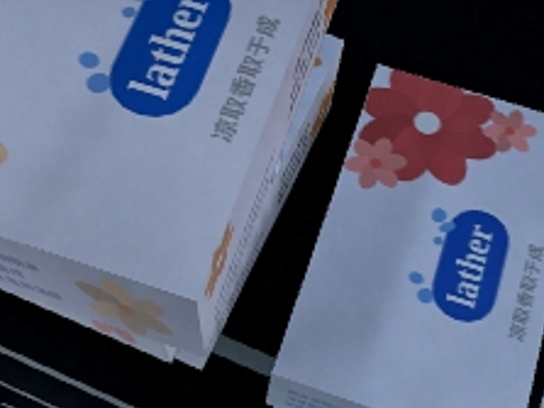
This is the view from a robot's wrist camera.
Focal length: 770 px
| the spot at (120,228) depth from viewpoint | 123 mm |
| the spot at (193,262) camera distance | 121 mm |
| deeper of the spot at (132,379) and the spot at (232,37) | The spot at (132,379) |
